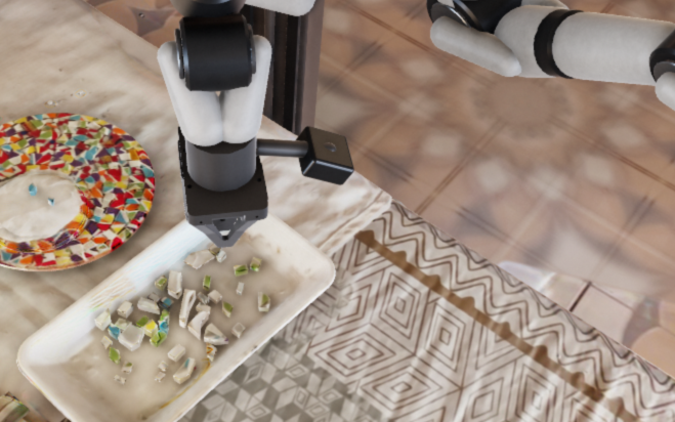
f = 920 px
Input: I want the one farther from the camera, the surface at (47,33) or the round colourful mosaic plate at (83,231).
Output: the surface at (47,33)
Input: Work out which of the surface at (652,259) and the surface at (349,264) is closer to the camera.
Output: the surface at (349,264)
Input: Give the 3D distance separating the surface at (349,264) and the round colourful mosaic plate at (83,231). Give it in centimeters. No need to be exact.
Output: 26cm
Input: Less than 300cm between the lens and the surface at (502,227)?
Output: yes
Input: Estimate the distance from the camera to the surface at (269,377). Give it in centimeters. No need to be exact.
Output: 84cm
Input: What's the distance from my viewpoint to the surface at (567,72)? Give it in centimeters. No need to be exact.
Output: 85cm
